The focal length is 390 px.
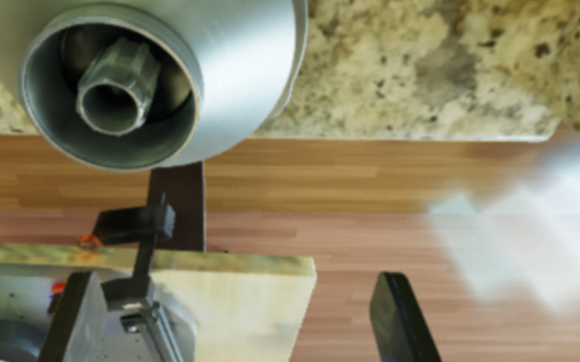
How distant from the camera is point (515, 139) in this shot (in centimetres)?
26.0

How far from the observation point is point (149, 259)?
38.0 centimetres

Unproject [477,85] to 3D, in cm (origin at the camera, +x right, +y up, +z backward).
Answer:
(10.0, 5.3, -22.8)

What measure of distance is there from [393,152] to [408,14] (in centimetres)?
131.1

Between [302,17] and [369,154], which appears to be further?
[369,154]

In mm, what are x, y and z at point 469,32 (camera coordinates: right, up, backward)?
(88, 75, -205)

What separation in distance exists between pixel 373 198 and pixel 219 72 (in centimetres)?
153.2

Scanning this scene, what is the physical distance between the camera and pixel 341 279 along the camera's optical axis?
196.2 centimetres

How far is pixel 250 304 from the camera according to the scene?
1.471ft

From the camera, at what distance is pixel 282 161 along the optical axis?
143.5 cm

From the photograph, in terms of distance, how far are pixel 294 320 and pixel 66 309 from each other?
1.350ft

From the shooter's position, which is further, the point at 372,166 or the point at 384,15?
the point at 372,166

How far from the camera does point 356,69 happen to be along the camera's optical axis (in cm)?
21.0

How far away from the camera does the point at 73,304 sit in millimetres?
91

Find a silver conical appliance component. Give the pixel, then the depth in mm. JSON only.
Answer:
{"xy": [137, 41], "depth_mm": 125}

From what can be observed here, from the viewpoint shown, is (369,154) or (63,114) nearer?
(63,114)

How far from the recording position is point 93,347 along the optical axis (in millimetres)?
101
